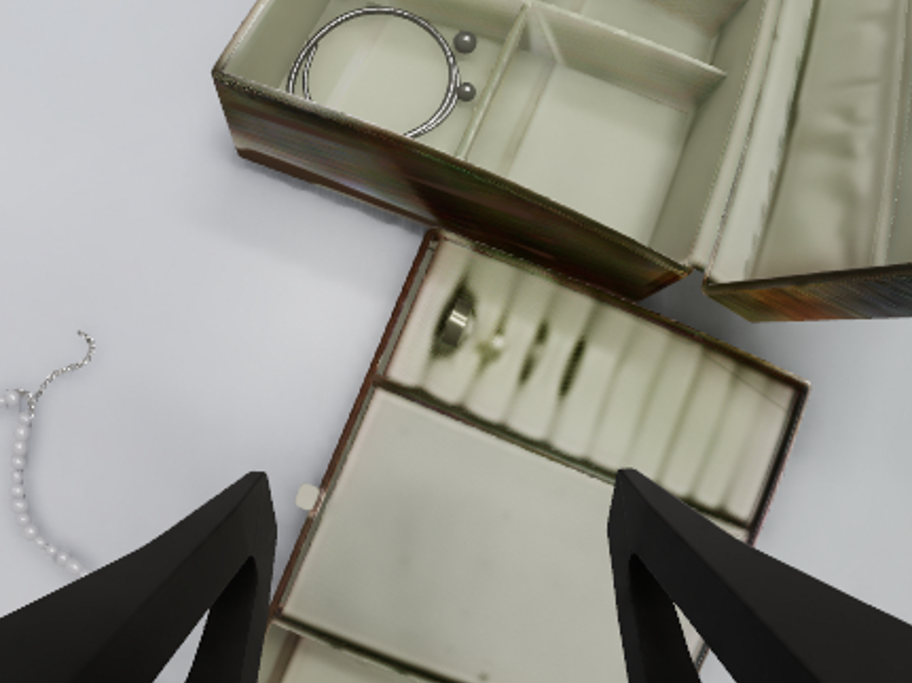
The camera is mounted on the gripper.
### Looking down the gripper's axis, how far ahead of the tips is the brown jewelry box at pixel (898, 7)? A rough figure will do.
Approx. 5 inches.

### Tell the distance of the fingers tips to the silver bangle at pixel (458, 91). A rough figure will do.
Approx. 8 inches.

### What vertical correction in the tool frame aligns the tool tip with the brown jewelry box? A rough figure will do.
4 inches up.

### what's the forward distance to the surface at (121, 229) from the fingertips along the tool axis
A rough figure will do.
Approx. 7 inches.

